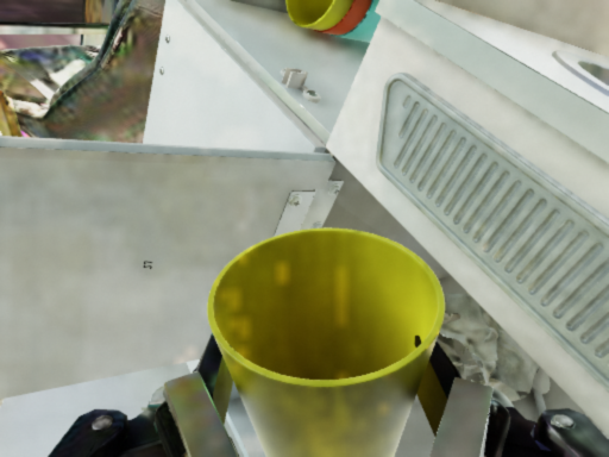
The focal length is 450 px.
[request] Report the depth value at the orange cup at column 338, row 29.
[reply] 43.7 centimeters
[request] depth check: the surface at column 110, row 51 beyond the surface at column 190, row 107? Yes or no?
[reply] Yes
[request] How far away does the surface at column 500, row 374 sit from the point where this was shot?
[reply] 38.7 centimeters
